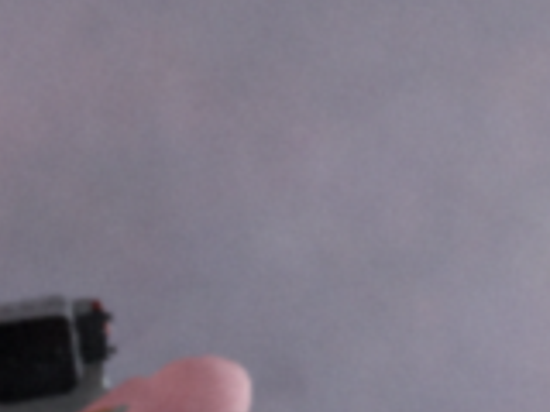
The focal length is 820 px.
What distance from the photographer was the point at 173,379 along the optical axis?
196 mm

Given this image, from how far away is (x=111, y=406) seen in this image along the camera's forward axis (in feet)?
0.792

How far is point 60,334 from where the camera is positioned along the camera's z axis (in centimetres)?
36.0

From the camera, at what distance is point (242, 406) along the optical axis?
0.648 feet

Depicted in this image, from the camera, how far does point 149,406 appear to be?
7.60 inches

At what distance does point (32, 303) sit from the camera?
368mm

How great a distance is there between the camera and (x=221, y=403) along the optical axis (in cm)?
19.4

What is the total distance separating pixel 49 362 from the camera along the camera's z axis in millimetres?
373

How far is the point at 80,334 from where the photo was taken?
371mm
